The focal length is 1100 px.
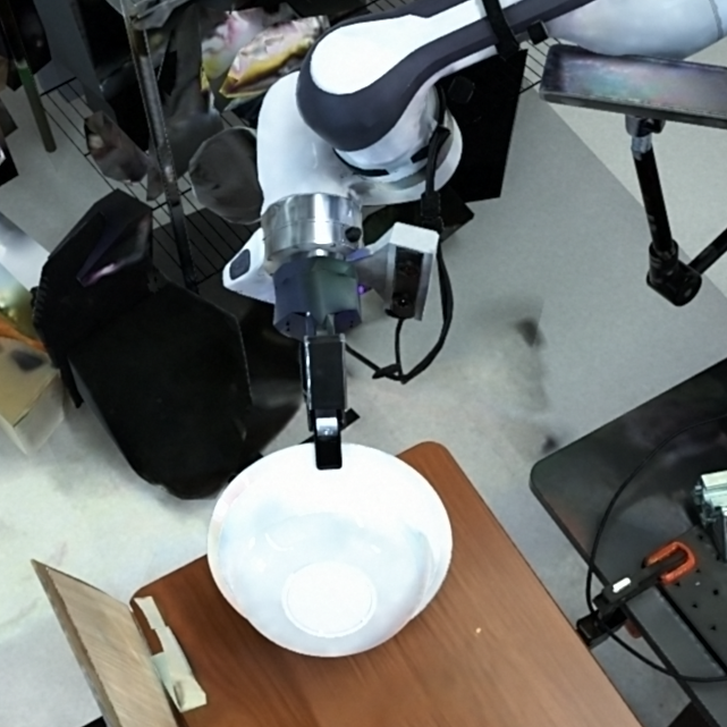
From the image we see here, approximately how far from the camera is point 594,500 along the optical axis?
110.5 centimetres

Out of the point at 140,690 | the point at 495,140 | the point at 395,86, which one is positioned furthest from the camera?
the point at 495,140

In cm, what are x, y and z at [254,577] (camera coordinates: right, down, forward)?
(-8.7, 17.0, 86.4)

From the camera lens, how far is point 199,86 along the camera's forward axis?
5.607 ft

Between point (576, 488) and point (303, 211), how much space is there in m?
0.42

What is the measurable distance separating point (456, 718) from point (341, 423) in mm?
279

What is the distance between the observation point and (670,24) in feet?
2.80

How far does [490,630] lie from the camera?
987 mm

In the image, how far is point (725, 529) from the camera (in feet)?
3.42

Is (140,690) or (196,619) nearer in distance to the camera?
(140,690)

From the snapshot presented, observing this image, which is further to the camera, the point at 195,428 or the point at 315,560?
the point at 195,428

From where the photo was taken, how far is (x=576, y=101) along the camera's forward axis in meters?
0.89

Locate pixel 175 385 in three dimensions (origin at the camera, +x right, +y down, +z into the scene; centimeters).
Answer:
(-31.4, 3.6, 181.8)

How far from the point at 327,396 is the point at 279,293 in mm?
109

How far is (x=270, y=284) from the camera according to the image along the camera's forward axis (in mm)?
973

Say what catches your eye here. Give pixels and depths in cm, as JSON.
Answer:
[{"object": "white bowl", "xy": [377, 518], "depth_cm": 85.7}, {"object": "rucksack", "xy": [148, 355], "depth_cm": 180.5}, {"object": "light wood panel", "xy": [107, 640], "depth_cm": 88.4}]

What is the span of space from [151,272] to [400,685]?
43.92 inches

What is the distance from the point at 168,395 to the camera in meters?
1.82
